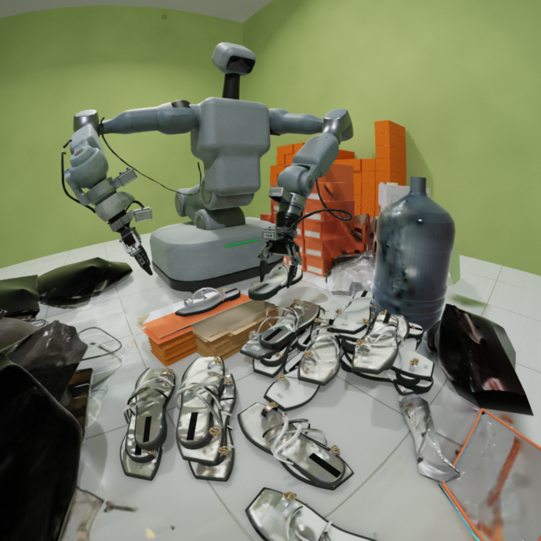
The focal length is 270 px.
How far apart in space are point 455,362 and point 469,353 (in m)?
0.040

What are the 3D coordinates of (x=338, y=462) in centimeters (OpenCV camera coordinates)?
(11.5, 32.6, 36.7)

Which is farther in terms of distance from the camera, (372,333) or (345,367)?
(345,367)

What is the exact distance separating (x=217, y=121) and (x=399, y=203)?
67.6cm

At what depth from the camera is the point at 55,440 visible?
0.267m

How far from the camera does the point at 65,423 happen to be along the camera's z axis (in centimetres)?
30.7

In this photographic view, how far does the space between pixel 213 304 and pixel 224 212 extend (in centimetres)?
49.0

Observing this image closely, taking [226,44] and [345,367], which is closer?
[345,367]

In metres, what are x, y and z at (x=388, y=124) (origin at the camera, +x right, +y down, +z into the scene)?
(0.804, -0.996, 1.541)

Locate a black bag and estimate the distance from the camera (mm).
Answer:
[457,338], 531 mm

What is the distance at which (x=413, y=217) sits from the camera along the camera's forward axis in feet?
2.227

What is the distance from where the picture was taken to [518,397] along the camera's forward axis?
1.247 feet

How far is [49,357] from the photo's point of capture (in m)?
0.430

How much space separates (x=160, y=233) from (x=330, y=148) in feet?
2.789

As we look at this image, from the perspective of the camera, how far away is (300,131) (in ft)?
3.189

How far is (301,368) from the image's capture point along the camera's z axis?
1.874ft

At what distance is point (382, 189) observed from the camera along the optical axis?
3.408ft

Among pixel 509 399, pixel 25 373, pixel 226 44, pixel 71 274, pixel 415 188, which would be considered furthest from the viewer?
pixel 71 274
